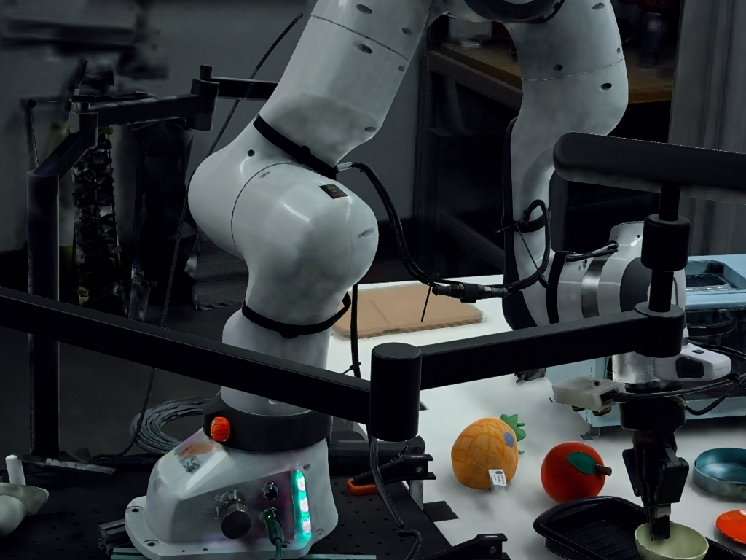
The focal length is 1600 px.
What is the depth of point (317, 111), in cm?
156.0
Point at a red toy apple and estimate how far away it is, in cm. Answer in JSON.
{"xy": [565, 460], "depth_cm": 196.5}
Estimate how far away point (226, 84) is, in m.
2.019
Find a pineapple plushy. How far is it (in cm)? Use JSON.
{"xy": [482, 447], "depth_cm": 200.5}
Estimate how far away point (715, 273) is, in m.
2.311
